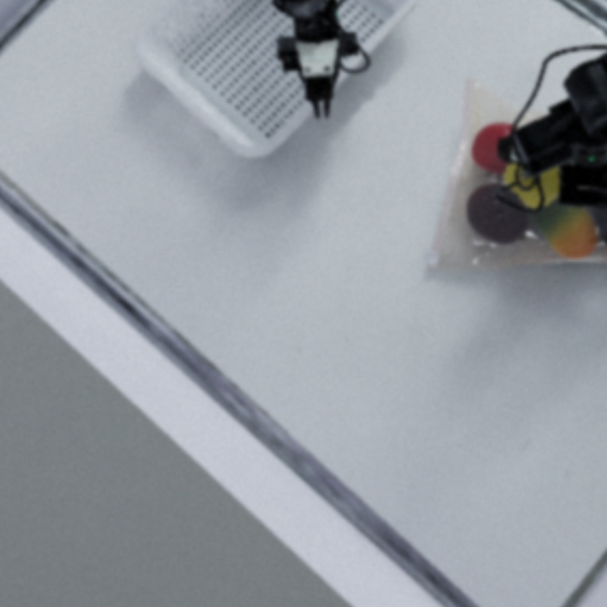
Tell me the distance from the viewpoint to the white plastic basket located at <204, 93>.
I'd estimate 1.78 meters.
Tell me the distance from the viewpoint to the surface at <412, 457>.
I'd estimate 1.65 meters.
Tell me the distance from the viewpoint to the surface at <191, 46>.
I'd estimate 1.80 meters.
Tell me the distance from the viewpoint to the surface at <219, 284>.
I'd estimate 1.73 meters.
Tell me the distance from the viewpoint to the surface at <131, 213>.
I'd estimate 1.77 meters.
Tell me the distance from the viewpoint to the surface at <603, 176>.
I'd estimate 1.48 meters.
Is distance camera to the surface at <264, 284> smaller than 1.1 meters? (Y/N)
N
